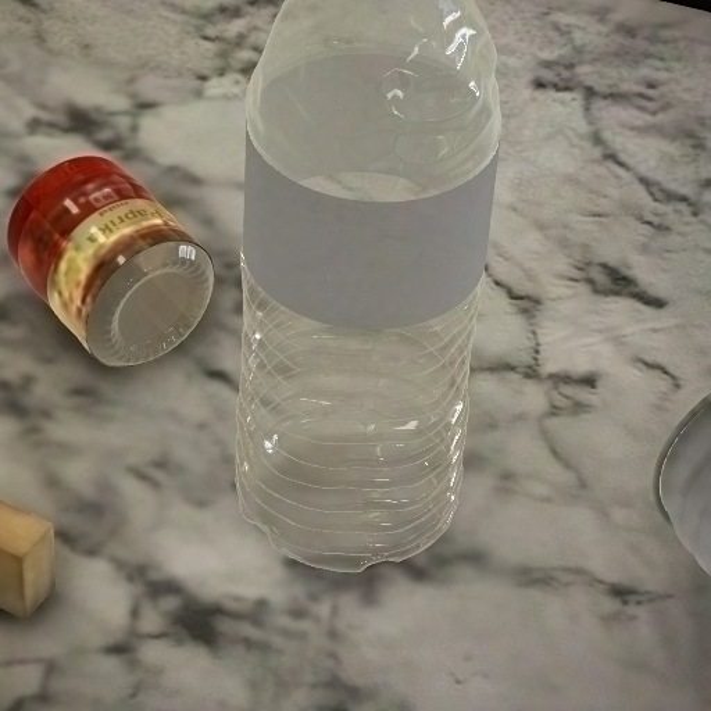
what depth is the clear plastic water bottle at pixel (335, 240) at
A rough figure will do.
0.58 meters
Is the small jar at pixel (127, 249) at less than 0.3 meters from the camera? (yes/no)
no
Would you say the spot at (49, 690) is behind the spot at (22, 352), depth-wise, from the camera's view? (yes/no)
no
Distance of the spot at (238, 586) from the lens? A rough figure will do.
0.66 meters
